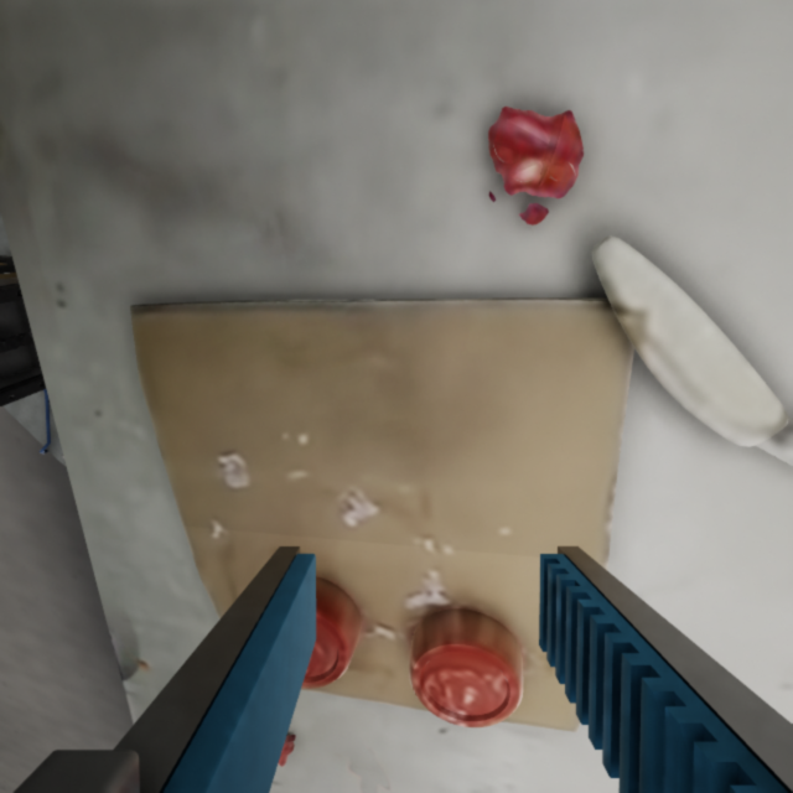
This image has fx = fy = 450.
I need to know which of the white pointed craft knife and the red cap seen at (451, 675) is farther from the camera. the red cap
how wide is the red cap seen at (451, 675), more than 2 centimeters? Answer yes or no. yes
